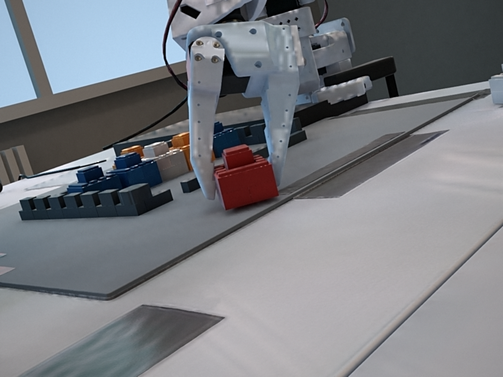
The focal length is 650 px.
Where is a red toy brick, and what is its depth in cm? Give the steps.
Pixel: (247, 180)
Opposite edges: (235, 146), (250, 203)
Apparent size = sqrt((250 - 235)^2 + (203 - 146)^2) = 59 px
True size ≈ 3.5 cm
Distance from the camera = focal length * true size / apparent size = 650 * 3.5 / 59 = 38.6 cm
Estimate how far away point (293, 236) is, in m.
0.302
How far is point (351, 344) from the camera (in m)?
0.184
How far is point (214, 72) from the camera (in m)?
0.380
